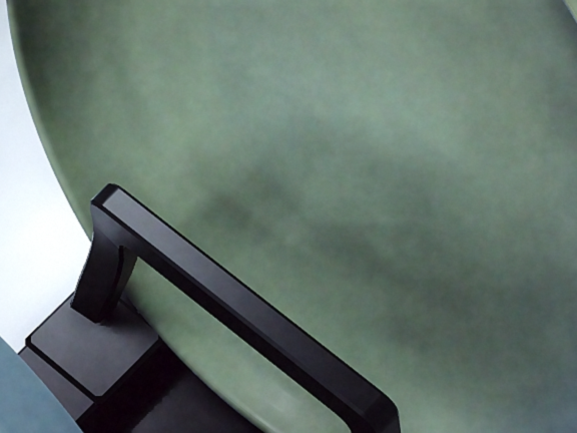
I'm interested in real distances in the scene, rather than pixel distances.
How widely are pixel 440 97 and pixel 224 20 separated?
0.215 ft

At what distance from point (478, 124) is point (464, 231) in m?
0.032

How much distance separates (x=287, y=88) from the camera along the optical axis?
0.548m

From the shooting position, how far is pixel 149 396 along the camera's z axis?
599 millimetres

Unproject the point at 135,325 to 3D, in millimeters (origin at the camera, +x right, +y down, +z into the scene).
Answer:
(-40, 28, 595)

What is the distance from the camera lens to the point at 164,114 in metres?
0.581

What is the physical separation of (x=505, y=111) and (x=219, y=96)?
0.092 metres

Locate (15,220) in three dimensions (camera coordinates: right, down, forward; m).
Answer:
(-0.077, 0.001, 0.640)

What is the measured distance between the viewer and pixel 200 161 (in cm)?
58.2

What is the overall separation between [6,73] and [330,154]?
15.0 centimetres

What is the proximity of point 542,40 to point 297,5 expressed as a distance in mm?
72

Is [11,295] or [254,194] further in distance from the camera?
[11,295]

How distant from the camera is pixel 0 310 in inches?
24.69

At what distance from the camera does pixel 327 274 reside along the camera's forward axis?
572 millimetres

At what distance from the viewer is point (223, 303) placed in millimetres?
539

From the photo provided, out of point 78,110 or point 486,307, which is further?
point 78,110

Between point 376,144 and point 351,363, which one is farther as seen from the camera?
point 351,363

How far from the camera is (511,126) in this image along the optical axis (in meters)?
0.503

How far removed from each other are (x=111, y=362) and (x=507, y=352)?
0.111 m

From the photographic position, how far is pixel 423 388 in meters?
0.563

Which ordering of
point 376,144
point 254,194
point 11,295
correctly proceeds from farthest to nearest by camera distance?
point 11,295
point 254,194
point 376,144

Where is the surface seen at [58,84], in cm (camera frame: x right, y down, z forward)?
(-5.9, -3.4, 58.2)

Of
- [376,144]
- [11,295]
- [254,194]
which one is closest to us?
[376,144]
